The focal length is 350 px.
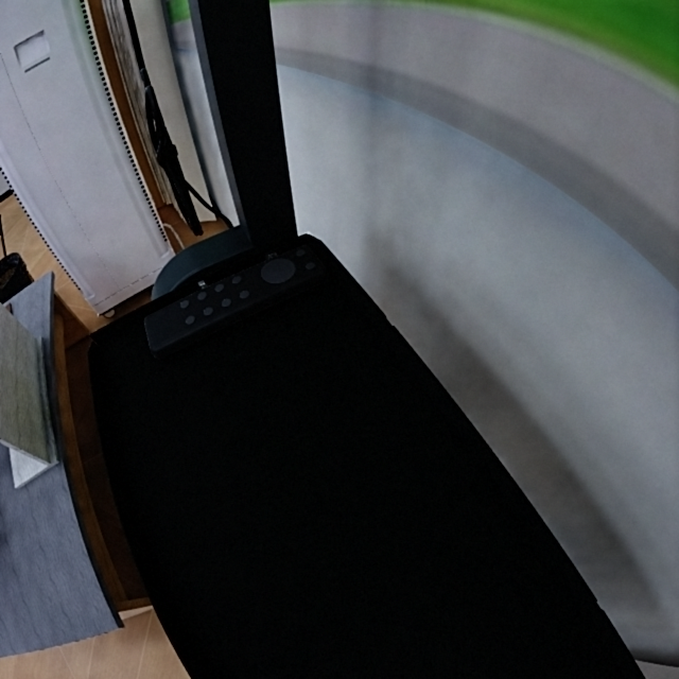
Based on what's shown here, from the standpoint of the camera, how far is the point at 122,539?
62.4cm

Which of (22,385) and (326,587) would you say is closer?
(326,587)

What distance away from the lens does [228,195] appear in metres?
0.931

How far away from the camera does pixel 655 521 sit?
0.161 metres

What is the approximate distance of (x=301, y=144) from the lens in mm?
394

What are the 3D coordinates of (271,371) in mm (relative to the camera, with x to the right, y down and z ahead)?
(-47, 22, 232)

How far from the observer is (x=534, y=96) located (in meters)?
0.133

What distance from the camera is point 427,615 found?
144 mm

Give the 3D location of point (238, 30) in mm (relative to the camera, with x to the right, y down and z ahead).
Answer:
(-59, -179, 138)

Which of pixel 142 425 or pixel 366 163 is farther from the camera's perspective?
pixel 366 163

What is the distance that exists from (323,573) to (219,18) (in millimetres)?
316

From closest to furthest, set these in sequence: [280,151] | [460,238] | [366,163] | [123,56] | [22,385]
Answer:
[280,151], [460,238], [366,163], [22,385], [123,56]

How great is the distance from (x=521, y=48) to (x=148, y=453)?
33.1 centimetres

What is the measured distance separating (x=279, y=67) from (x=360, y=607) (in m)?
0.522

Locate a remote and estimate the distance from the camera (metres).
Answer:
[213, 300], 0.249 metres

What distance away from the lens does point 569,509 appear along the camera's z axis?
259 mm

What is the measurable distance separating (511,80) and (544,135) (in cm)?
3.7

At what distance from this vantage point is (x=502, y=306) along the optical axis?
24.5cm
